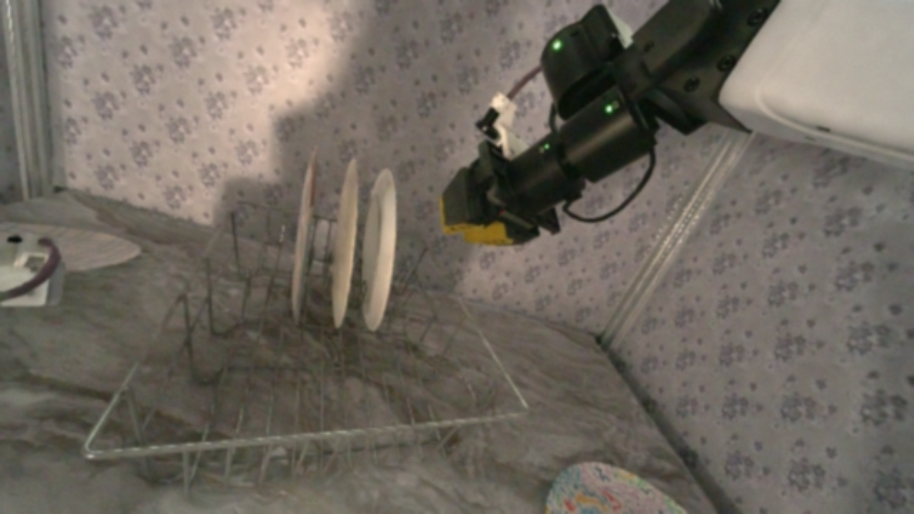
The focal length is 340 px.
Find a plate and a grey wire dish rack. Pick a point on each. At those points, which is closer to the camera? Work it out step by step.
Plate: at (300, 230), depth ≈ 37.5 cm
Grey wire dish rack: at (126, 383), depth ≈ 23.5 cm
Compare the depths: 23.5 < 37.5
Closer to the camera: grey wire dish rack
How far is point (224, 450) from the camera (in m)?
0.322
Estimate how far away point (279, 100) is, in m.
0.601
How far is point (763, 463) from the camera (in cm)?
50.5
